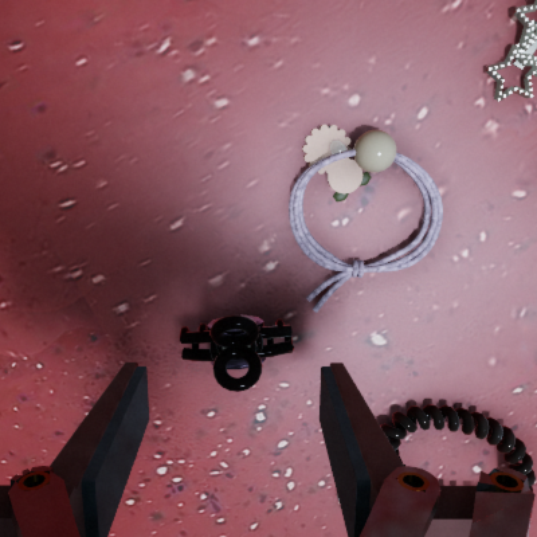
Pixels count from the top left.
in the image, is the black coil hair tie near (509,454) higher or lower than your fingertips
lower

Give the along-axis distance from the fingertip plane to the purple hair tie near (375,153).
0.017m

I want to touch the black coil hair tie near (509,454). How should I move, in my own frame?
0.109m right, 0.042m down, 0.025m forward

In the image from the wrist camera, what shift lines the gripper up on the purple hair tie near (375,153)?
0.047m right, 0.076m up

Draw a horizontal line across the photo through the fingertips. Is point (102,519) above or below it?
below

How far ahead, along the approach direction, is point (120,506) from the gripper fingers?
0.034m

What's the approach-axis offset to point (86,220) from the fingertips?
0.032m

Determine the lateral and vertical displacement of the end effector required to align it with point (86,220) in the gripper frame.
0.055m left, 0.051m up

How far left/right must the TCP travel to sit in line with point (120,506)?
0.051m left

